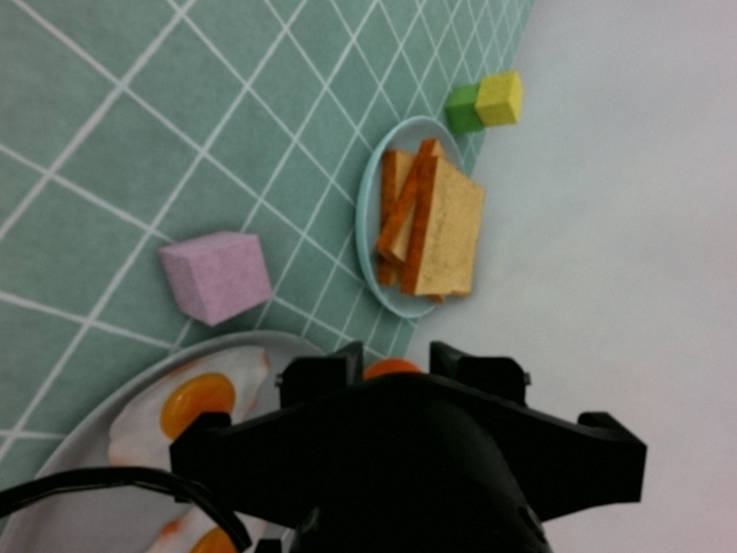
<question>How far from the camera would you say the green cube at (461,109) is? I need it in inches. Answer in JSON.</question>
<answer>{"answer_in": 13.5}</answer>
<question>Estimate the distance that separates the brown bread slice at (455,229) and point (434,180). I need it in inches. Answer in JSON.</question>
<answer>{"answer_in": 2.4}</answer>
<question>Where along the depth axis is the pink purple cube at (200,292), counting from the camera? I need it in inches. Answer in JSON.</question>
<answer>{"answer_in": 5.9}</answer>
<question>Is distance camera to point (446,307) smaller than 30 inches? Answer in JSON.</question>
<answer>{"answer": true}</answer>
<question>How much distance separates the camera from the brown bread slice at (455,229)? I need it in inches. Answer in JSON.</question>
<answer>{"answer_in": 11.9}</answer>
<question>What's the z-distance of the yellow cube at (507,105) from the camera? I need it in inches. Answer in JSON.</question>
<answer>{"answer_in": 12.3}</answer>
